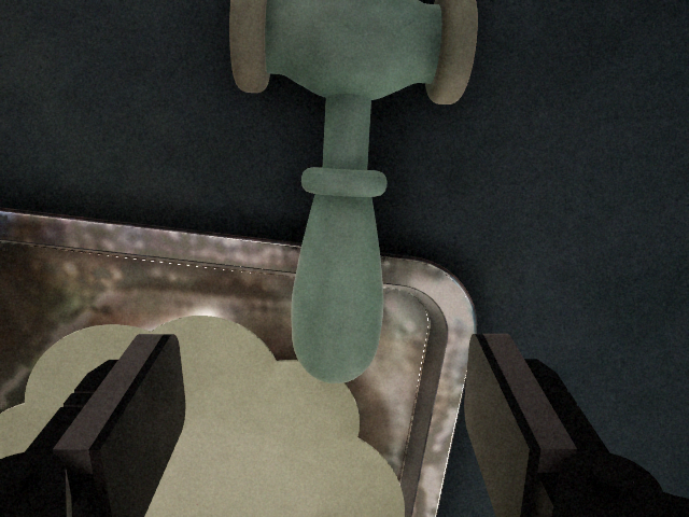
The camera sees the light green mallet at <436, 43> at a depth of 16 cm.
The light green mallet at <436, 43> lies at a distance from the point at <677, 400> of about 17 cm.
From the viewpoint of this photo, the point at <23, 246> is 21 cm away.
Measured in 3D, the distance from the point at <566, 289> to the point at <128, 46> is 18 cm.
